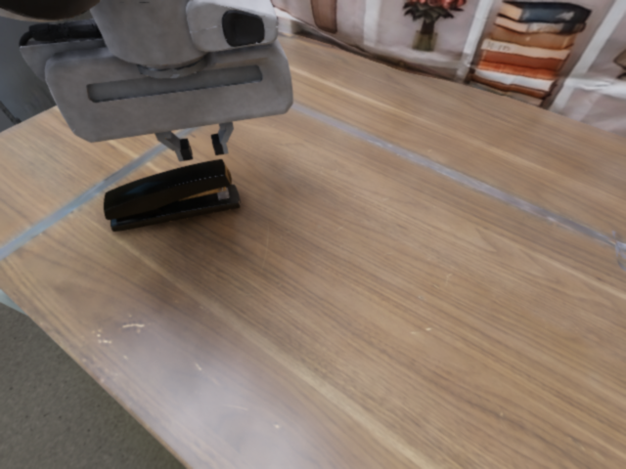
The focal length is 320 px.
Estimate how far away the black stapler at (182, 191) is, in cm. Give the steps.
Real size ≈ 14.6 cm
Edges: (103, 208), (231, 182)
Size in the image = √((231 − 103)² + (208 − 182)²) = 131 px
Distance from the camera = focal length × real size / size in the image = 320 × 14.6 / 131 = 35.7 cm
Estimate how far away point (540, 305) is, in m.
0.356
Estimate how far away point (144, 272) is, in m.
0.358
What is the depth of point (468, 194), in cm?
44.9
